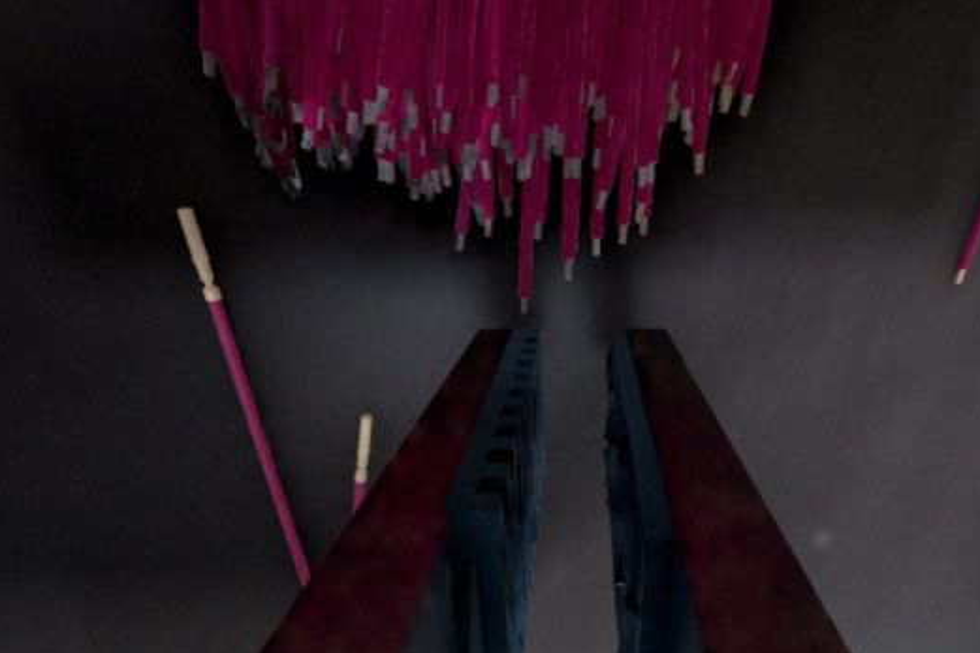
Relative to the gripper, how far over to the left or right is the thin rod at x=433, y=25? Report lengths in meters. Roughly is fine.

left 0.02 meters

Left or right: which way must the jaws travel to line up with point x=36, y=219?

left

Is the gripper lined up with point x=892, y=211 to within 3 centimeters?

no

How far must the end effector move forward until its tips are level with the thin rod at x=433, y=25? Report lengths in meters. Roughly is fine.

0.01 meters

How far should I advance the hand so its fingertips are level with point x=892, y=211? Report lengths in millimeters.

34 millimeters

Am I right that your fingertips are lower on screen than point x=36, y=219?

yes

